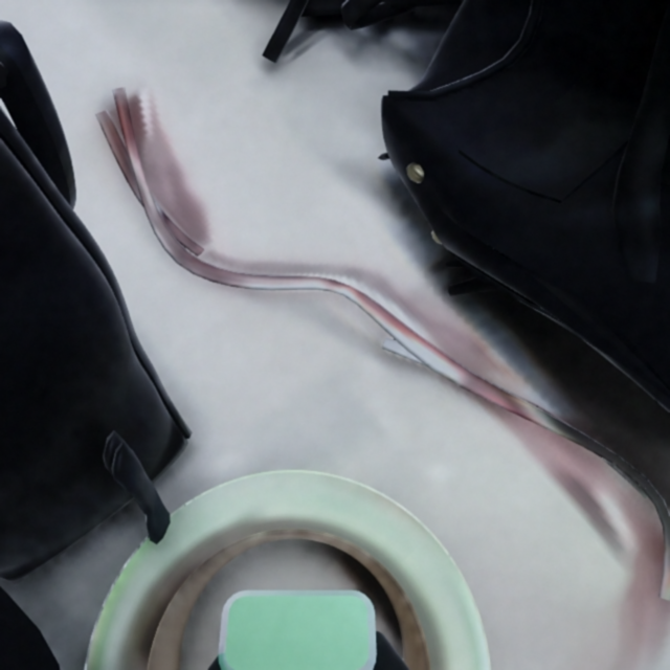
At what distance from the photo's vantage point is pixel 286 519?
19.7 cm

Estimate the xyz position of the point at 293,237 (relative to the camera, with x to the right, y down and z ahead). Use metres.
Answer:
(-0.018, -0.042, 0.287)

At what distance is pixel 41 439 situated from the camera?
14.0cm

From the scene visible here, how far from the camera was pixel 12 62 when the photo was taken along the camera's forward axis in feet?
0.49

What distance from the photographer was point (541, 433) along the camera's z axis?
0.26 m

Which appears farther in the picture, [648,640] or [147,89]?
[147,89]

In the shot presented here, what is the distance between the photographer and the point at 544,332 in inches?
10.90

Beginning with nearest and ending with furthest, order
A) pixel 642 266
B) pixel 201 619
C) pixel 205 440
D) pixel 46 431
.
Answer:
pixel 46 431 < pixel 642 266 < pixel 201 619 < pixel 205 440

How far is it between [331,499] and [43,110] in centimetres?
13.2

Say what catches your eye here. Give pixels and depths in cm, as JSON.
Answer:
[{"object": "green tape roll", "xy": [450, 622], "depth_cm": 18.9}, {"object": "thin pinkish strip", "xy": [128, 161], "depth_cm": 29.2}]

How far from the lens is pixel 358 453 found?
0.26 meters

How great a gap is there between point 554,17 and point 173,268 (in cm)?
17.4

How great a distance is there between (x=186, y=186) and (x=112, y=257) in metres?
0.04

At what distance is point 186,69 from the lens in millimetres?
314

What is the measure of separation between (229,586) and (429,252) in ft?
0.51

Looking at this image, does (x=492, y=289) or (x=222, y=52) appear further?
(x=222, y=52)

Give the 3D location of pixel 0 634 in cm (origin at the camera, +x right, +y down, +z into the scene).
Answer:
(-5.1, 4.5, 10.0)

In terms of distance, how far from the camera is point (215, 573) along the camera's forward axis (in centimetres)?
23.4
